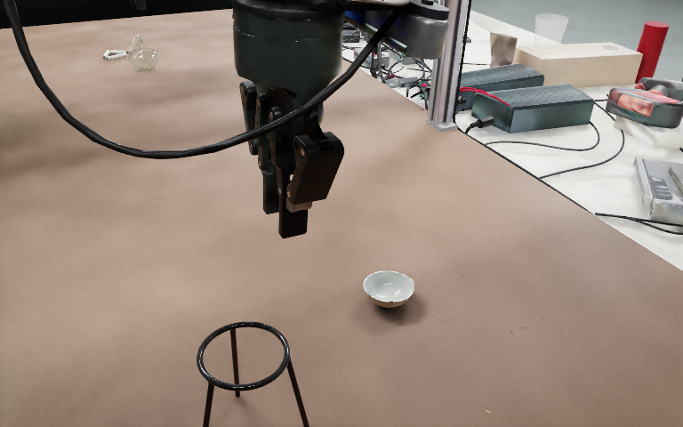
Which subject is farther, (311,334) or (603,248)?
(603,248)

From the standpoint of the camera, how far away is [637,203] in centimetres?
103.6

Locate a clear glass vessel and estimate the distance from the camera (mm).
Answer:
(146, 61), 1494 mm

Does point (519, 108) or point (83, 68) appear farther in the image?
point (83, 68)

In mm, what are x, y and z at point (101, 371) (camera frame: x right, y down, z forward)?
(-273, 180, 672)

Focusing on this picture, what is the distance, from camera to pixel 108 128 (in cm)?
123.7

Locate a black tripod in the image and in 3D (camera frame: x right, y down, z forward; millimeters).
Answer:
(211, 385), at (-110, 146, 501)

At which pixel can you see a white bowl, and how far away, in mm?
(390, 285), 802 mm

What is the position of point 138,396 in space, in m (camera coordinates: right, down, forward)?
(-0.221, 0.199, 0.644)

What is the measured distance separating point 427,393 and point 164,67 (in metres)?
1.235

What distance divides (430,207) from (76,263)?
1.825 feet

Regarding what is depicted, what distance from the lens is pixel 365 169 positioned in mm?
1107

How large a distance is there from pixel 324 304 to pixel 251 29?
471 mm

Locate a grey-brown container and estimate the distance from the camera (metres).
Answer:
(502, 53), 1.517 metres

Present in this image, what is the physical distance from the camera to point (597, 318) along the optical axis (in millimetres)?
769

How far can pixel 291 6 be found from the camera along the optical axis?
0.369 metres

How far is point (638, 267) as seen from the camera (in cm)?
86.6

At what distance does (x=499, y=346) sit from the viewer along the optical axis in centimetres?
72.1

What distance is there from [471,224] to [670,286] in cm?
29.3

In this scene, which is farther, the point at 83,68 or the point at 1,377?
the point at 83,68

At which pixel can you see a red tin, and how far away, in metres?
[651, 35], 1.504 metres

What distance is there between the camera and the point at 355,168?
1.109 m
